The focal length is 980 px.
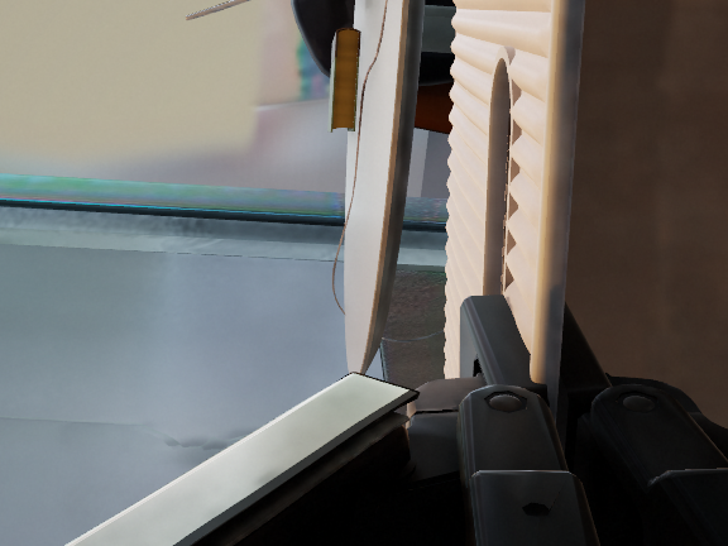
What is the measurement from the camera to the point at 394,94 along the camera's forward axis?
0.827m

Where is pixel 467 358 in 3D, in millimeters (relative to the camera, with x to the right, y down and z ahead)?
(17, 14, 161)

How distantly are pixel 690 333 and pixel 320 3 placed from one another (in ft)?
5.011

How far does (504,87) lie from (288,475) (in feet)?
0.343

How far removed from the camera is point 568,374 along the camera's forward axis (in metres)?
0.140

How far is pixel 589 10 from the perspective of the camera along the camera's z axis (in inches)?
10.84

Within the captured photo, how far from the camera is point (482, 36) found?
204 mm

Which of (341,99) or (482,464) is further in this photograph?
(341,99)

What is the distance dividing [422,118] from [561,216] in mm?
1908

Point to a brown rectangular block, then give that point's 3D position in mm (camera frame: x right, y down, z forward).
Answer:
(348, 73), at (-23, -289, 1428)

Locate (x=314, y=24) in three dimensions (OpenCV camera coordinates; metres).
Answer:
(-0.089, -0.444, 1.757)

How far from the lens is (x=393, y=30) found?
0.873 meters

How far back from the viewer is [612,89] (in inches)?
11.11

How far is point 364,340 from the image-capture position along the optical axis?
1.038 meters

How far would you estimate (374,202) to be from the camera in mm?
992

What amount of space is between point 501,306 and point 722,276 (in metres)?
0.164

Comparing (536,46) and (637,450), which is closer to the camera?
(637,450)

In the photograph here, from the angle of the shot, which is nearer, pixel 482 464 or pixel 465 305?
pixel 482 464
